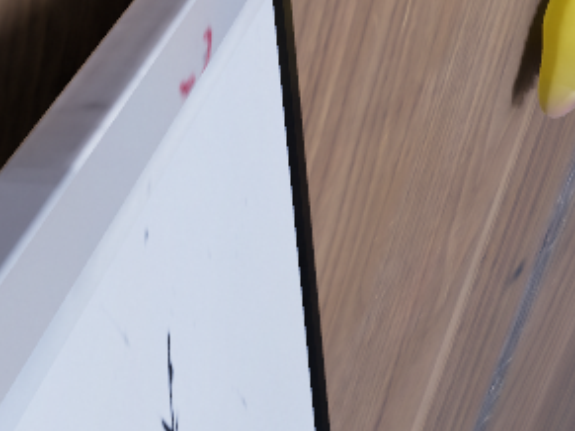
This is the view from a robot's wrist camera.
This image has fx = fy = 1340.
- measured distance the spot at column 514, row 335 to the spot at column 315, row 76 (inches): 12.1
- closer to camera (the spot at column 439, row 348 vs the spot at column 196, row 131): spot at column 196, row 131
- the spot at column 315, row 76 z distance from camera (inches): 14.0
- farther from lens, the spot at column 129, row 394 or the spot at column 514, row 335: spot at column 514, row 335
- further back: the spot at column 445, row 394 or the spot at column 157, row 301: spot at column 445, row 394
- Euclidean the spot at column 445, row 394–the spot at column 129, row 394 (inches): 15.4
